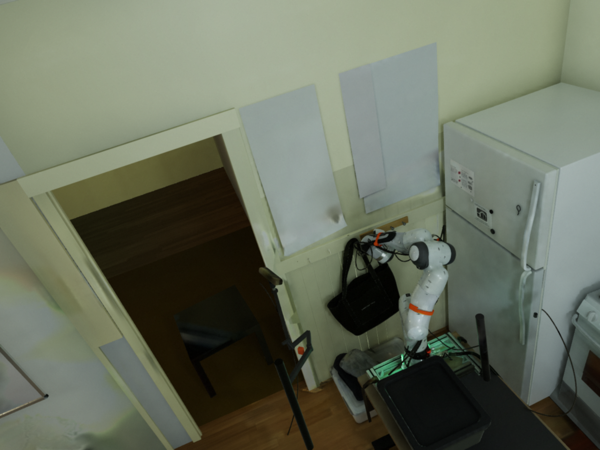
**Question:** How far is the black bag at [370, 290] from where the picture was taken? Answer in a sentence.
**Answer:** I'd estimate 2.68 m.

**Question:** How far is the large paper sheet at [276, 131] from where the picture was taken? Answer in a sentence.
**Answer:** I'd estimate 2.07 m.

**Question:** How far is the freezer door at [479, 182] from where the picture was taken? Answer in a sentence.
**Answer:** I'd estimate 2.18 m.

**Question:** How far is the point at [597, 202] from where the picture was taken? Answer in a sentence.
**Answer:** I'd estimate 1.92 m.

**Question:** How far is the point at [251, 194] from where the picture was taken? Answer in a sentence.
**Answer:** I'd estimate 2.17 m.

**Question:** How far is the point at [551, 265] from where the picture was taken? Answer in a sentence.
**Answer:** I'd estimate 2.03 m.

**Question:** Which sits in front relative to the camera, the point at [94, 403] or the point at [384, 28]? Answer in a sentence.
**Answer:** The point at [384, 28] is in front.

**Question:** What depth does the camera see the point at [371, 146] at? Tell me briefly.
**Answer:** Roughly 2.27 m from the viewpoint.

